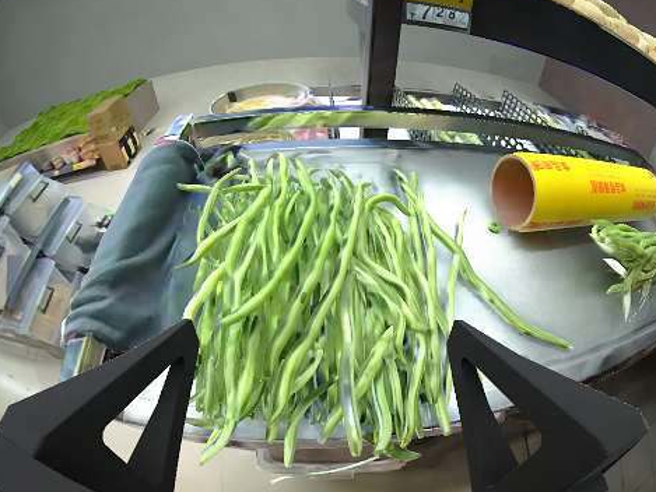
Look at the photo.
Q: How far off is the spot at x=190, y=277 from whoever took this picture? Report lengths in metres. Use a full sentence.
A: From the lens, the spot at x=190, y=277 is about 0.273m away.
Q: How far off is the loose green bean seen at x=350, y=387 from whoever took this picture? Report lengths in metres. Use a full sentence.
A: From the lens, the loose green bean seen at x=350, y=387 is about 0.167m away.
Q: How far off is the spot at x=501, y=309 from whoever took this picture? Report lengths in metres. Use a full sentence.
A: From the lens, the spot at x=501, y=309 is about 0.239m away.
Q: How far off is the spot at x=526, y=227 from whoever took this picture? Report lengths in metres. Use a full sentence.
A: From the lens, the spot at x=526, y=227 is about 0.276m away.
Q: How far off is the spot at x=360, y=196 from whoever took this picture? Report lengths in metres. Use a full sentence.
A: From the lens, the spot at x=360, y=196 is about 0.285m away.
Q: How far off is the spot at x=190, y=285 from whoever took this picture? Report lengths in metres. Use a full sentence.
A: From the lens, the spot at x=190, y=285 is about 0.268m away.
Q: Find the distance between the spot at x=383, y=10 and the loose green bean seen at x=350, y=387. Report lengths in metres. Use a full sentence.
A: The real-world distance between the spot at x=383, y=10 and the loose green bean seen at x=350, y=387 is approximately 0.404m.
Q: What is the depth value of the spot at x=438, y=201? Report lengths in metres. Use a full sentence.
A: The spot at x=438, y=201 lies at roughly 0.343m from the camera.
